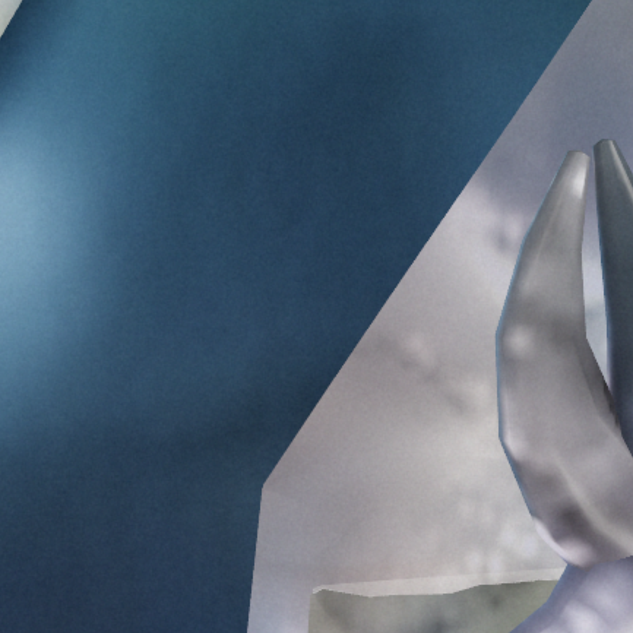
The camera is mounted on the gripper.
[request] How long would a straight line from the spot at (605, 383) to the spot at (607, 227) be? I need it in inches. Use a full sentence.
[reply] Between the spot at (605, 383) and the spot at (607, 227), the distance is 0.4 in.
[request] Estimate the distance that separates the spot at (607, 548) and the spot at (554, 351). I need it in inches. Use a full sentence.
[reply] The spot at (554, 351) lies at a distance from the spot at (607, 548) of about 0.5 in.
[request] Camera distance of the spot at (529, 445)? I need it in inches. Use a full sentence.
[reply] The distance between the lens and the spot at (529, 445) is 3.1 in.
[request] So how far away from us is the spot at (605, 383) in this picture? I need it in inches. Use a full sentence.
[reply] The distance between the lens and the spot at (605, 383) is 3.2 in.
